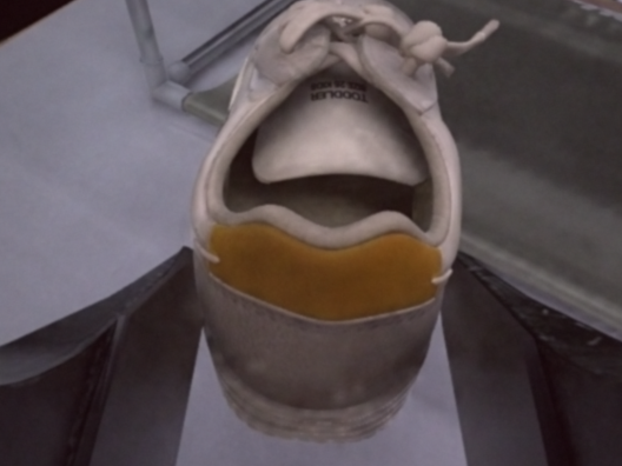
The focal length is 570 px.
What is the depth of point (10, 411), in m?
0.063
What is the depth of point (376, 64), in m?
0.132
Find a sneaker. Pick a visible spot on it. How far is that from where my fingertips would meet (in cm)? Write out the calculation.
Where the fingertips would meet: pixel (320, 247), depth ≈ 14.2 cm
Sneaker: pixel (359, 146), depth ≈ 13.9 cm
Forward = object depth - fingertip depth = 13.9 - 14.2 = -0.3 cm
Right of the fingertips ≈ 1.0 cm
Down from the fingertips ≈ -2.5 cm
Total distance = sqrt(forward^2 + right^2 + down^2) = sqrt((-0.3)^2 + 1.0^2 + (-2.5)^2) = 2.7 cm
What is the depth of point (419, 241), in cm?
10.5
